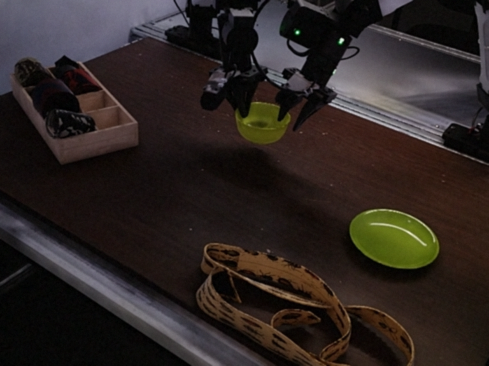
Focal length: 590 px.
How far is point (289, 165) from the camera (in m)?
1.183
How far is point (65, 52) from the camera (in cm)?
151.5
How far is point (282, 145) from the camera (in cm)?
124.1
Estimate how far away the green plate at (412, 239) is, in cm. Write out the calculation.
Real size ~ 15.2 cm
Edge pixels: (350, 224), (437, 253)
Apparent size = sqrt((437 - 350)**2 + (253 - 224)**2) = 92 px
Depth = focal length * real size / apparent size = 590 * 15.2 / 92 = 97.5 cm
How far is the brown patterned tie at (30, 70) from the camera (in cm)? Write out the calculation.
Real size ~ 6.2 cm
Edge pixels: (16, 78), (42, 65)
Apparent size = sqrt((42 - 16)**2 + (78 - 65)**2) = 29 px
Depth = focal length * real size / apparent size = 590 * 6.2 / 29 = 126.1 cm
